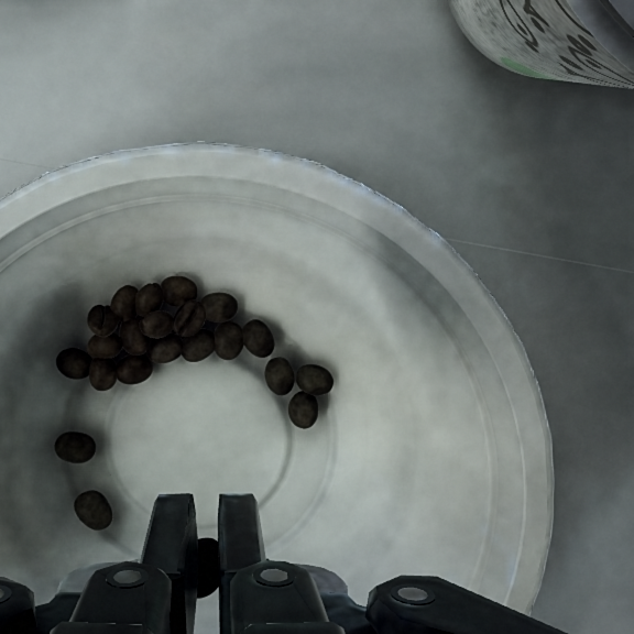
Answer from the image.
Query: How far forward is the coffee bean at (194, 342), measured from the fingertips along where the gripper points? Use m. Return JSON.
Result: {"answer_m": 0.076}
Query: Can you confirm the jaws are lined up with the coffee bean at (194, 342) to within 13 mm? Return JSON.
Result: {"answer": false}
